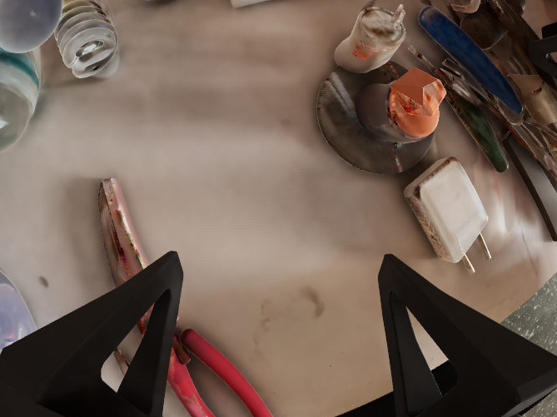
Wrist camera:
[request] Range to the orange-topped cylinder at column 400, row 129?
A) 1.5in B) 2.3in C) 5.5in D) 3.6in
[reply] C
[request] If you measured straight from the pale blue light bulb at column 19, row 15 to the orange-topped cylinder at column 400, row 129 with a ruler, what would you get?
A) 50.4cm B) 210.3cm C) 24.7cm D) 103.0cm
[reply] C
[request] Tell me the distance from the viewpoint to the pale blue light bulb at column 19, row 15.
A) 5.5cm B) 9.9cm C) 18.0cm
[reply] B
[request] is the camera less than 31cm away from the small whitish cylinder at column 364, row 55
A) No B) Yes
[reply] B
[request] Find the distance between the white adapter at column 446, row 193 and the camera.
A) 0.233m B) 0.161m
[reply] B
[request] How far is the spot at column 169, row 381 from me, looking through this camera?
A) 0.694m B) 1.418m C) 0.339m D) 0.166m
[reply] D
